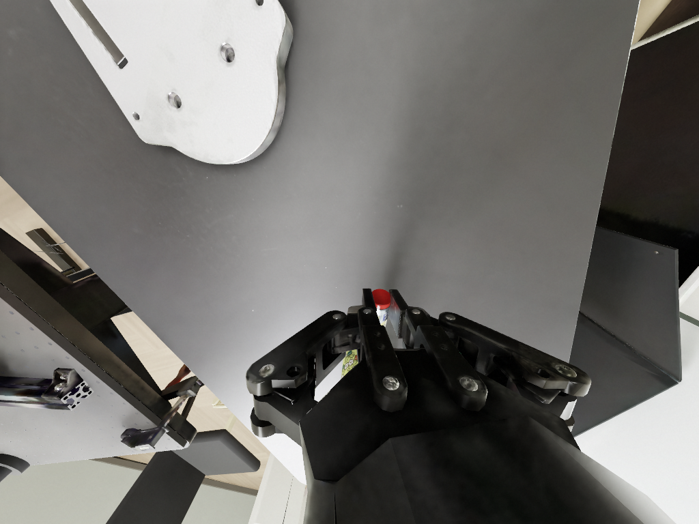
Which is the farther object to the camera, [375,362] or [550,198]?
[550,198]

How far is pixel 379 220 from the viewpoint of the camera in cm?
26.0

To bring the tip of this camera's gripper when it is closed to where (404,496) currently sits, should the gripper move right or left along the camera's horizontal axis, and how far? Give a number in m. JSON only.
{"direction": "left", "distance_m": 0.016}

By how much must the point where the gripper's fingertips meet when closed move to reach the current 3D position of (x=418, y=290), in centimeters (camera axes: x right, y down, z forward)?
(7.8, 1.1, 13.4)

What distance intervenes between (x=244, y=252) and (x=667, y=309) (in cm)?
89.2

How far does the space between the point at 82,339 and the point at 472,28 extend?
0.65 metres

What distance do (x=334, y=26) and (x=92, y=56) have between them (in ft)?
0.73

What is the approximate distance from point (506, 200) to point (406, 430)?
27.5cm

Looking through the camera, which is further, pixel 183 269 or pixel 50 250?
pixel 50 250

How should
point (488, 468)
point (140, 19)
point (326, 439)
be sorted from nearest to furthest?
1. point (488, 468)
2. point (326, 439)
3. point (140, 19)

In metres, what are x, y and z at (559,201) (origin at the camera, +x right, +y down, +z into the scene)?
(0.245, -0.070, 0.239)

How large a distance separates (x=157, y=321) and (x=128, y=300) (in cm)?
5.5

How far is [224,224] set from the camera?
0.899 ft

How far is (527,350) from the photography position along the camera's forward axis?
9.2 centimetres

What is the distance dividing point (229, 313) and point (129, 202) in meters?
0.20

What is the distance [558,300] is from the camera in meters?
0.30

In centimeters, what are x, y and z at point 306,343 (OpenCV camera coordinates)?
(-2.0, 3.7, 9.4)

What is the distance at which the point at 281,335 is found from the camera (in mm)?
361

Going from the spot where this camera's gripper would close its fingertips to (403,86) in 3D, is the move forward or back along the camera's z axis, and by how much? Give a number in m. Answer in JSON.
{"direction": "forward", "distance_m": 0.029}

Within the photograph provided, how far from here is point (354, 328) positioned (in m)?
0.12

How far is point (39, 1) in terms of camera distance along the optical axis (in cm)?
18.7

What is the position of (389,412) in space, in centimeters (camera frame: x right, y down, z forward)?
(1.3, 4.8, 6.5)

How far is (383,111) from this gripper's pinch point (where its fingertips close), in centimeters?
19.0

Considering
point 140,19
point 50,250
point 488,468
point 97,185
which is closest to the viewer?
point 488,468

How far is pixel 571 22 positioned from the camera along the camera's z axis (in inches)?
6.89

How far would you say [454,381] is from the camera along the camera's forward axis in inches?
2.70

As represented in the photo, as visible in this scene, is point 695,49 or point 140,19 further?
point 695,49
